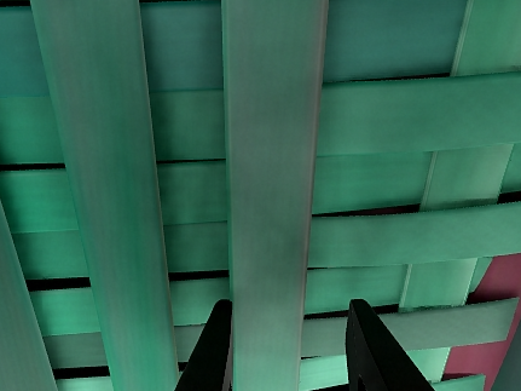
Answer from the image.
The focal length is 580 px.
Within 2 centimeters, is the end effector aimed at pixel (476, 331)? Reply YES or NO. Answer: NO
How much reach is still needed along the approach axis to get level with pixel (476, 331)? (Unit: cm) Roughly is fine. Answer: 1 centimeter
